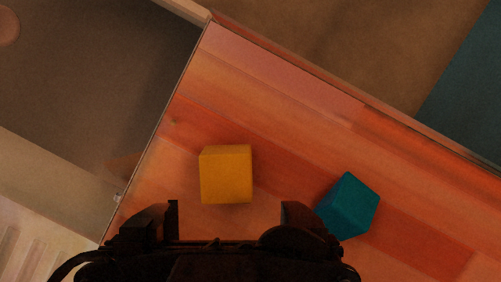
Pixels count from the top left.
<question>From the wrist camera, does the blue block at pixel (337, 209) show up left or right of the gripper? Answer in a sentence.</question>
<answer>Relative to my fingers, the blue block at pixel (337, 209) is on my right.</answer>
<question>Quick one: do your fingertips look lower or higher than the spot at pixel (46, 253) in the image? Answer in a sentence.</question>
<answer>The fingertips are higher in the image.</answer>
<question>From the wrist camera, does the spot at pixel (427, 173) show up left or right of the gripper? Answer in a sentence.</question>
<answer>Relative to my fingers, the spot at pixel (427, 173) is on my right.</answer>
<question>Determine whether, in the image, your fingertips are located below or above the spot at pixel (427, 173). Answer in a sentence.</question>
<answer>In the image, the fingertips are below the spot at pixel (427, 173).</answer>
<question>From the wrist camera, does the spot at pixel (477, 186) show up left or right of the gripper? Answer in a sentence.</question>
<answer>Relative to my fingers, the spot at pixel (477, 186) is on my right.</answer>
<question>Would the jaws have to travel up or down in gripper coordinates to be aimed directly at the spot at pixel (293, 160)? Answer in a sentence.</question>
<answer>In the gripper frame, the vertical direction toward the spot at pixel (293, 160) is up.</answer>
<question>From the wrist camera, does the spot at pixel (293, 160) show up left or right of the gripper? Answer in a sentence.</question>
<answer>Relative to my fingers, the spot at pixel (293, 160) is on my right.</answer>
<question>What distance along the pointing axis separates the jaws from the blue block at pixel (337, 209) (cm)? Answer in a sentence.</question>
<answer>The fingertips would draw even with the blue block at pixel (337, 209) after a forward move of 2.6 centimetres.</answer>
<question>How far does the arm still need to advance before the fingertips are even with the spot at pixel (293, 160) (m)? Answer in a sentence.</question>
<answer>Projected onto the approach axis, the distance from the fingertips to the spot at pixel (293, 160) comes to 0.043 metres.</answer>
